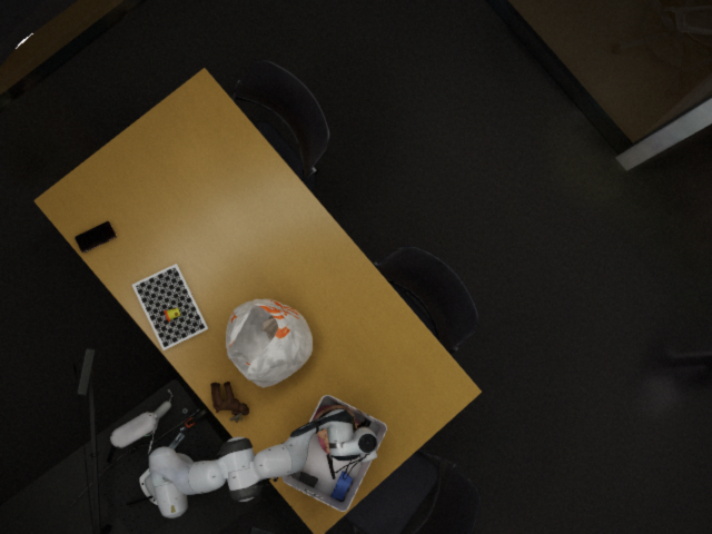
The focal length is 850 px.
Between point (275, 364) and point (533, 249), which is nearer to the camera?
point (275, 364)

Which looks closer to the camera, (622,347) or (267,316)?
(267,316)

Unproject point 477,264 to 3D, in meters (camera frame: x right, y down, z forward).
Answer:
(0.668, -0.015, 4.660)

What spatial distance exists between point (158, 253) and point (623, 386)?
8.676ft

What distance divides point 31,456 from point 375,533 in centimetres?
186.7

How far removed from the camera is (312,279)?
3564mm

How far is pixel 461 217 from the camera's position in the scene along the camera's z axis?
15.358 feet

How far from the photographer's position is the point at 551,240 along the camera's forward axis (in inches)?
185.43

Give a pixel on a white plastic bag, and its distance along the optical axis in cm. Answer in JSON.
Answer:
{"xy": [261, 361], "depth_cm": 328.5}

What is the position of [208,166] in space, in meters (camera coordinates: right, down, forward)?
(-0.621, -0.424, 3.581)

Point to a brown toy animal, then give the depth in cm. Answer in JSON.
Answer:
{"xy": [227, 404], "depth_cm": 342.7}

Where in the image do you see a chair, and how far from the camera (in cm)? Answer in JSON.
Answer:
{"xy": [308, 135], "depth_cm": 363.6}

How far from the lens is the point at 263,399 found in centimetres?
349.1

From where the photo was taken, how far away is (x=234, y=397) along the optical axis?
11.379 ft

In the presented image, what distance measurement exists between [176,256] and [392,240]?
4.780ft

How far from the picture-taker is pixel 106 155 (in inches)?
139.78

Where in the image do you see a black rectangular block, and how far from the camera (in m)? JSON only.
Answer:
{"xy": [88, 237], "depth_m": 3.490}

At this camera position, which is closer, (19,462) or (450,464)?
(450,464)

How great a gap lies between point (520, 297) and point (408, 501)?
4.676 feet

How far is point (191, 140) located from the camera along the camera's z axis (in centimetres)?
358.7

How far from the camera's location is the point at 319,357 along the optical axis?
138.97 inches
